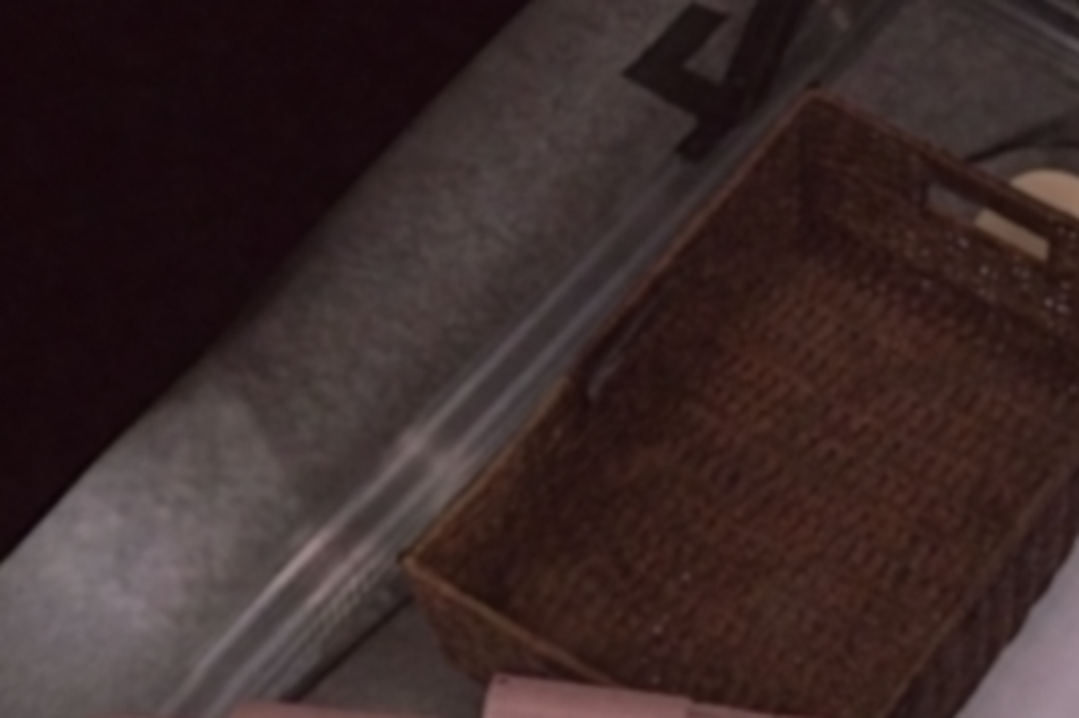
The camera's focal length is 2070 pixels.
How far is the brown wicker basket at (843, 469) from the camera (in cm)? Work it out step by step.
Actual size ≈ 28.2 cm
Edges: (610, 312), (1027, 621)
Apparent size = √((1027 − 610)² + (621 − 312)²) = 519 px
Depth = focal length × actual size ÷ apparent size = 2070 × 28.2 ÷ 519 = 112.5 cm
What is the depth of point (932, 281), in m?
1.27
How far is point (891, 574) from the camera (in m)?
1.17
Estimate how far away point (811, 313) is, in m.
1.26
